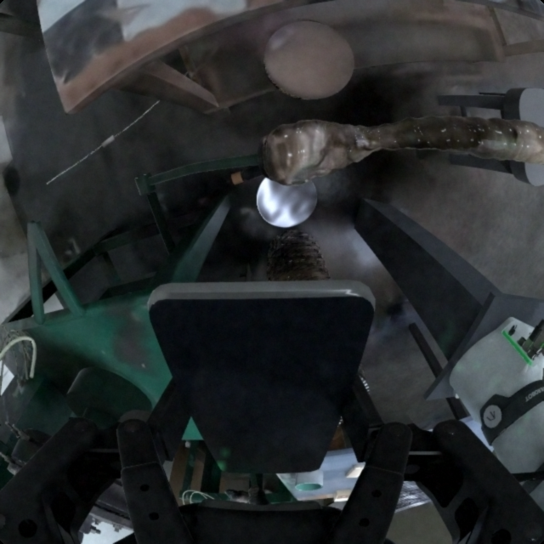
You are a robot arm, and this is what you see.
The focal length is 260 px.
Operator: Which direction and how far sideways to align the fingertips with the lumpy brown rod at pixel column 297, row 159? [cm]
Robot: 4.6 centimetres right
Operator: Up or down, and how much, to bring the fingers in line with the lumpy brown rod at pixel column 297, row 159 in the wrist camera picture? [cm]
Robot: 20.0 centimetres up
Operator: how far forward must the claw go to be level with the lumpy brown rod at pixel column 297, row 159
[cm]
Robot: About 33.8 centimetres
